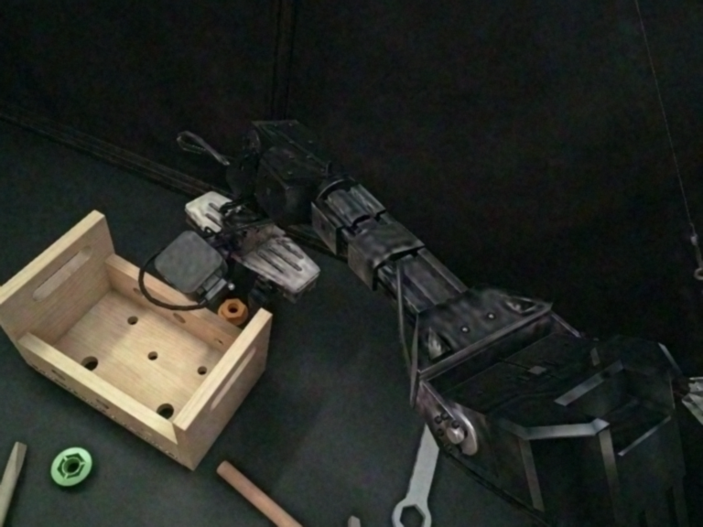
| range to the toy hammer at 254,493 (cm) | 50.6 |
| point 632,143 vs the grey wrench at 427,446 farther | grey wrench at 427,446 |
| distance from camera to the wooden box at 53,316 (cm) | 52.4 |
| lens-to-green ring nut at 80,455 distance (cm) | 49.9 |
